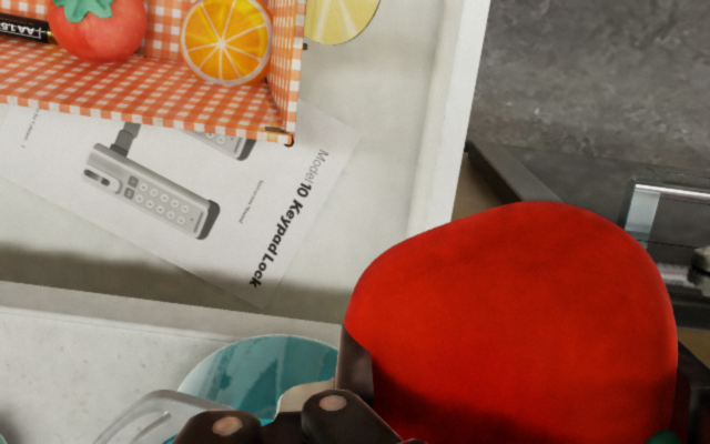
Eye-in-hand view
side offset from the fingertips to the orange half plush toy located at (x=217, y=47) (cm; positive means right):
-11.5
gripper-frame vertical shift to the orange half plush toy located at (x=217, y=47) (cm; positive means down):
-7.3
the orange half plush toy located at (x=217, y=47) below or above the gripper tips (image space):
above
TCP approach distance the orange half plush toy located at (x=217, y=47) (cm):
23.6
